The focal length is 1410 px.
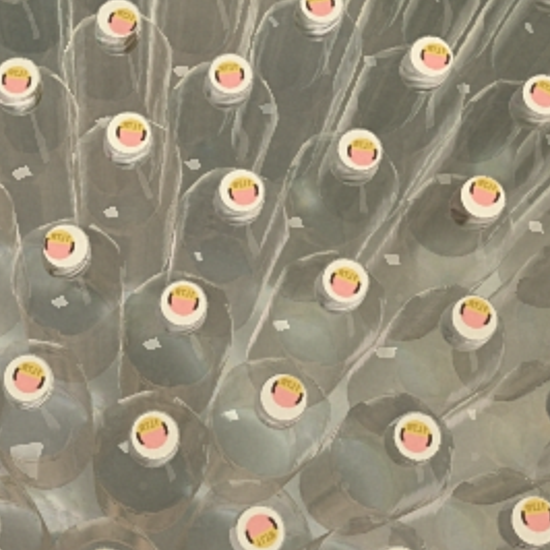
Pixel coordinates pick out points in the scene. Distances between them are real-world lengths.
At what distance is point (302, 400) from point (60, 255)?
6.20 inches

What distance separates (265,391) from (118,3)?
0.817 ft

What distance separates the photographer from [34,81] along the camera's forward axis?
817 millimetres

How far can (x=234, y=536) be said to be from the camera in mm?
768

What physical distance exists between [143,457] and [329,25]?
283mm

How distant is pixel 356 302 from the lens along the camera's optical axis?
0.816 metres

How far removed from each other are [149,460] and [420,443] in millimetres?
149

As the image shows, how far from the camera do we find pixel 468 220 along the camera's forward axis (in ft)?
2.762

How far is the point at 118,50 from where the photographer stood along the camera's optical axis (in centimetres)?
84.8

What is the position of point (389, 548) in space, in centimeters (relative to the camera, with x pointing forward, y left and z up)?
(78.1, -6.0, -14.5)

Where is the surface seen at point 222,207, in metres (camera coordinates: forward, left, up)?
(0.822, 0.031, 0.039)

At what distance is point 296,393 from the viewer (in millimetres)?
794

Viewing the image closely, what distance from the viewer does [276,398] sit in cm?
79.2

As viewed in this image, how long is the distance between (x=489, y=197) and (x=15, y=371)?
29.2cm

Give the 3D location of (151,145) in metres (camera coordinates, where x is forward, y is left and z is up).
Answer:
(0.834, 0.073, 0.077)

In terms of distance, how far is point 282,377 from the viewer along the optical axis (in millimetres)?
796

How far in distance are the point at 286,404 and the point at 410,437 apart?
7.0 centimetres

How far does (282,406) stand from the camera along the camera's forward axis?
792 mm
